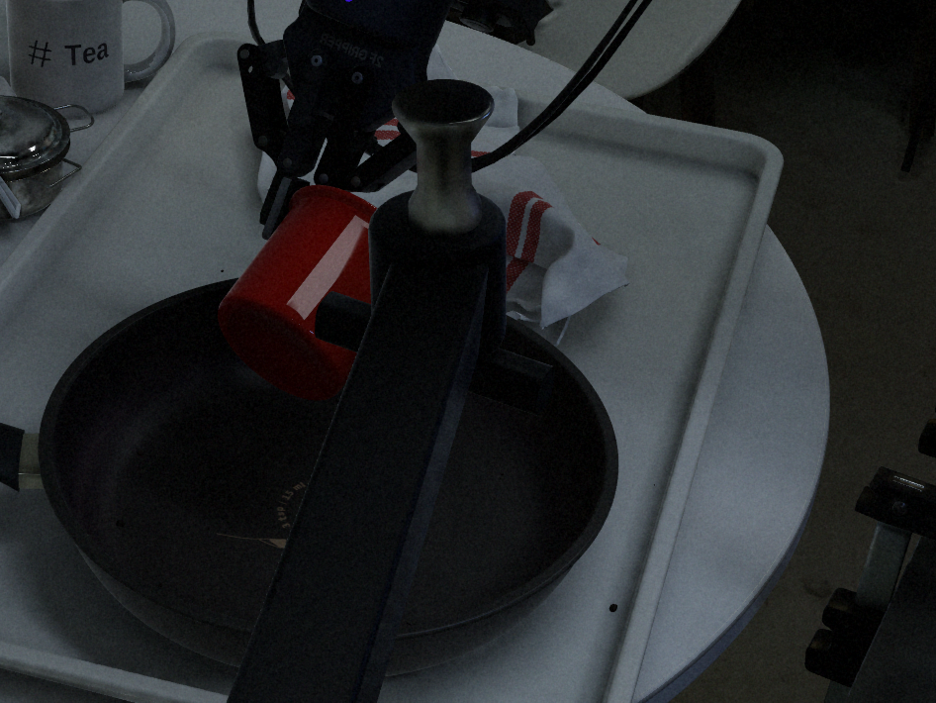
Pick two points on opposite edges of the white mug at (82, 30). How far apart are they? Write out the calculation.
True size ~ 12.0 cm
Opposite edges: (7, 35), (174, 25)
Apparent size = sqrt((174 - 7)**2 + (35 - 25)**2) = 167 px
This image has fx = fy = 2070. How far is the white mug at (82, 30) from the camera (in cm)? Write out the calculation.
Depth = focal length * true size / apparent size = 2070 * 12.0 / 167 = 148.7 cm
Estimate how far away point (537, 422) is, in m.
1.208
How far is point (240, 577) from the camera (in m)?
1.103
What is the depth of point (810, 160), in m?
2.999
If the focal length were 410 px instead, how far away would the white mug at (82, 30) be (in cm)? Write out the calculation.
Depth = focal length * true size / apparent size = 410 * 12.0 / 167 = 29.5 cm
